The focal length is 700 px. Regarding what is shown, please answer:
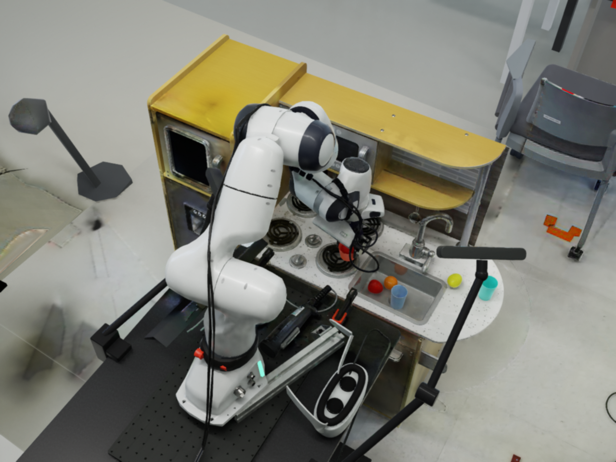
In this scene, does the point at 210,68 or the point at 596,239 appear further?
the point at 596,239

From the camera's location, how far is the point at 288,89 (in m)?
2.003

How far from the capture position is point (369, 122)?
6.304 feet

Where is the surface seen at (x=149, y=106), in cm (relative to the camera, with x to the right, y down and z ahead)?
(-43.3, -34.2, 191.7)

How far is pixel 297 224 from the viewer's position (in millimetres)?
2219

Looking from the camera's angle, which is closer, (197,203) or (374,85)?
(197,203)

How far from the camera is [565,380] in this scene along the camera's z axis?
99.50 inches

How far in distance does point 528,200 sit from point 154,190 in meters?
1.666

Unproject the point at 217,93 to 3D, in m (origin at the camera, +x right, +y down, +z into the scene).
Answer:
(-0.254, -0.386, 1.959)

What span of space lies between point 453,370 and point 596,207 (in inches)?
33.32

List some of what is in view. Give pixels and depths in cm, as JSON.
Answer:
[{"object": "headset", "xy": [332, 417], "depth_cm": 158.1}, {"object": "tap spout", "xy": [441, 215], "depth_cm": 201.4}, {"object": "grey chair", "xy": [552, 110], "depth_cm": 244.4}]

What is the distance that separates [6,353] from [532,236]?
2145 mm

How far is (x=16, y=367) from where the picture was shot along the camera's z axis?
2.509m

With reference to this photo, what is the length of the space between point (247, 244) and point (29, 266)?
1270 millimetres

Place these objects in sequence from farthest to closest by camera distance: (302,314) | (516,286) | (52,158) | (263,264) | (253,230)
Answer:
(52,158)
(516,286)
(263,264)
(302,314)
(253,230)

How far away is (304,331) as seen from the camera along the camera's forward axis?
1787 mm

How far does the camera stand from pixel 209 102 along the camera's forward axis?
193.1 centimetres

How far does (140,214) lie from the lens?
301.7 cm
